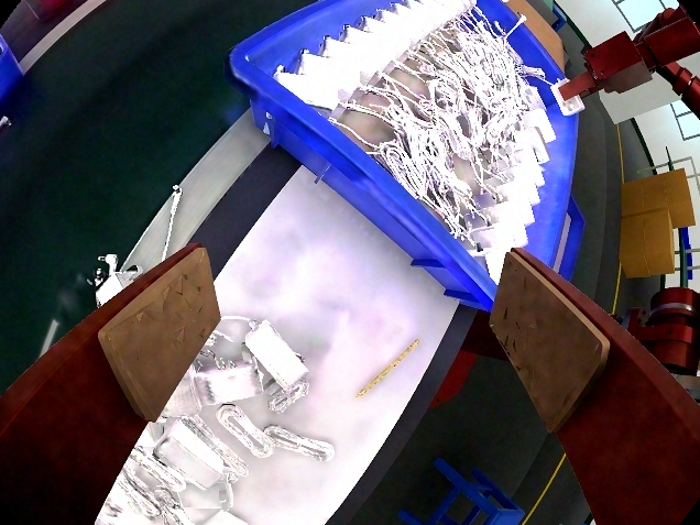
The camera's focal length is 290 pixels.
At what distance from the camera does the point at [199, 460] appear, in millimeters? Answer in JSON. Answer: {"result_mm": 162}
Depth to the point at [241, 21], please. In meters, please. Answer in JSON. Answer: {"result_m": 0.252}
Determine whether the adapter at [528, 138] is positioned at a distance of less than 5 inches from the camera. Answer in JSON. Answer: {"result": false}
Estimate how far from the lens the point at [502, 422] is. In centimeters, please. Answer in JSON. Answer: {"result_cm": 131.3}
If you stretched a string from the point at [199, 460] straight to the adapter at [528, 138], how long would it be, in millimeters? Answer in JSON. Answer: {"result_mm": 504}
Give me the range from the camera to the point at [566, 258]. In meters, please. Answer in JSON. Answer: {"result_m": 1.132}
